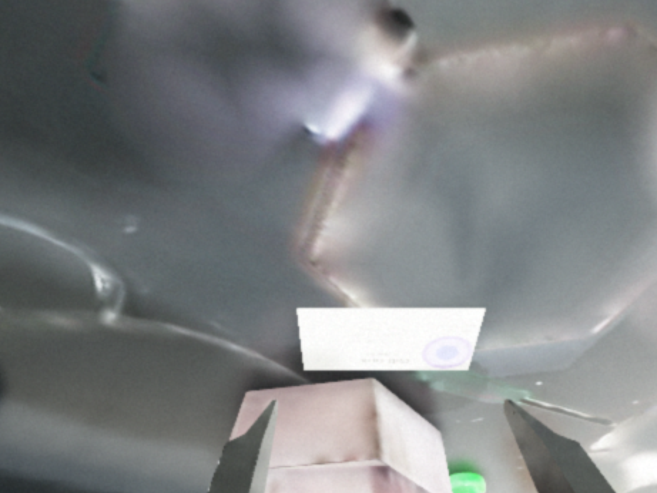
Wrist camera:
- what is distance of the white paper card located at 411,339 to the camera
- 0.201 m
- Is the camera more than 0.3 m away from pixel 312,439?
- No
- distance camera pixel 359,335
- 0.201 m
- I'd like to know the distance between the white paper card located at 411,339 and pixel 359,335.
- 0.027 m
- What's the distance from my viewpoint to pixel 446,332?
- 0.197 m
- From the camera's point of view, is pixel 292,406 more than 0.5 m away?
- No
